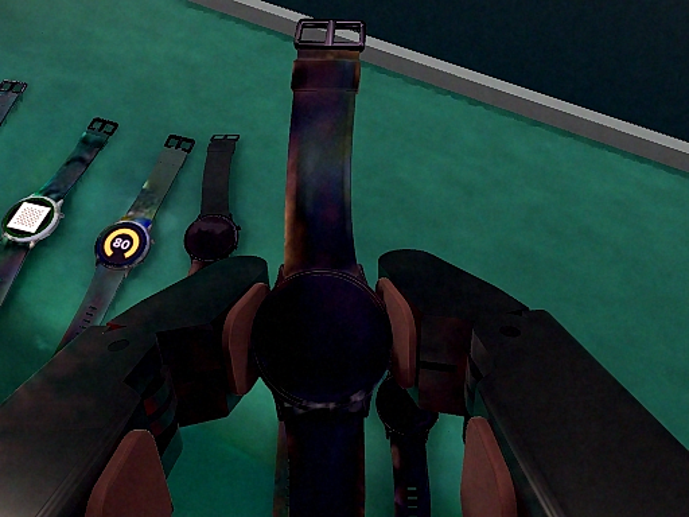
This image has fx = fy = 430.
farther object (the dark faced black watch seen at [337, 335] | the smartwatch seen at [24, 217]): the smartwatch
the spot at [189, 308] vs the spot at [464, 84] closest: the spot at [189, 308]
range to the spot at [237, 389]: 0.127 m
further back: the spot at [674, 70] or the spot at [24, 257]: the spot at [674, 70]
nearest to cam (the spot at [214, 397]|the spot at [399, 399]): the spot at [214, 397]
